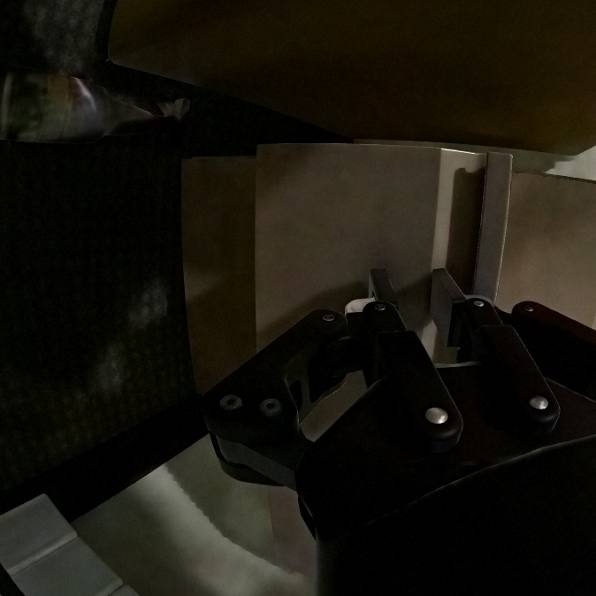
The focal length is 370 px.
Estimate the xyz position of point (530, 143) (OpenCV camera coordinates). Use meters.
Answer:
(0.462, -0.301, 0.577)

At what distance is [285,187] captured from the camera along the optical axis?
0.605ft

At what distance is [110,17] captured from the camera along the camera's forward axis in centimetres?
37.5

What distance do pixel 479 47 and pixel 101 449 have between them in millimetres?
752

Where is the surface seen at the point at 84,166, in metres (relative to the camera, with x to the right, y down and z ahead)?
(-0.311, -0.173, 0.437)

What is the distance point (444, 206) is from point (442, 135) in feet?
2.118

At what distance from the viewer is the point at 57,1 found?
0.975ft

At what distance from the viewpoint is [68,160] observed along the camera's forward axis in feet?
1.355

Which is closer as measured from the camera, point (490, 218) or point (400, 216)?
point (490, 218)

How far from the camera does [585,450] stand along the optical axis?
0.110ft

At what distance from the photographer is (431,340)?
16.9cm

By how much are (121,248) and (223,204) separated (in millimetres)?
200

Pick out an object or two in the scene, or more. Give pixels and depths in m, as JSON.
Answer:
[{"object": "bottle", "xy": [72, 103], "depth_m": 0.344}]

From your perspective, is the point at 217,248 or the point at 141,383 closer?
the point at 217,248

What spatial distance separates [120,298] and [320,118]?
0.485 meters

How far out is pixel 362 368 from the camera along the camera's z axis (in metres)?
0.126

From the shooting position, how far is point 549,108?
331 mm
